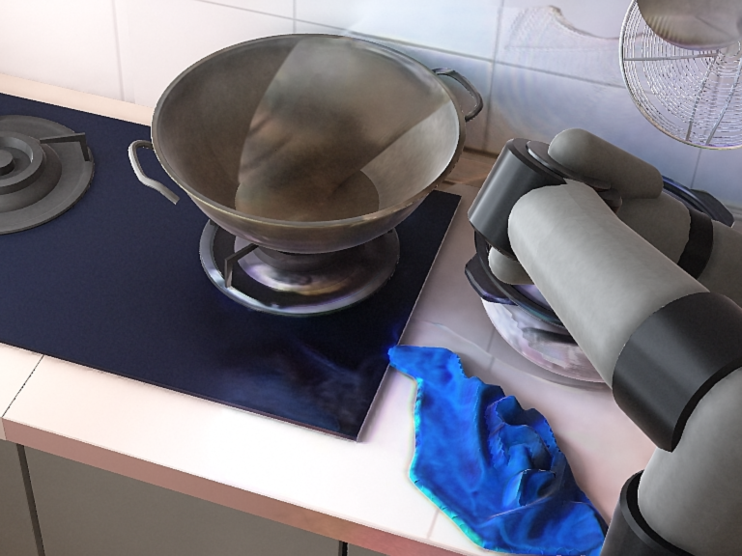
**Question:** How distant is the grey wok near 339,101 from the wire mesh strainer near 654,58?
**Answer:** 0.42 m.

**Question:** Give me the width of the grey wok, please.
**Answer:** 0.32 m.

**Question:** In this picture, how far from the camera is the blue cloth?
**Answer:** 1.50 m.

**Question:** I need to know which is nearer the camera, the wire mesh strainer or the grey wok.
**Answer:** The wire mesh strainer.

